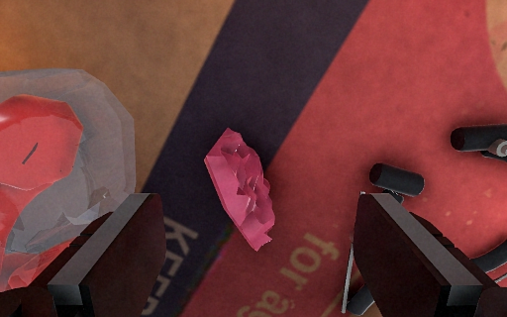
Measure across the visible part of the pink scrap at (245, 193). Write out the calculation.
Real size ≈ 5.3 cm
Edges: (221, 135), (265, 242)
Apparent size = √((265 − 221)² + (242 − 135)²) = 116 px
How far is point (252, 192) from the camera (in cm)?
13.5
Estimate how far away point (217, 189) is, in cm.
11.9
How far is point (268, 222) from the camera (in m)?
0.138
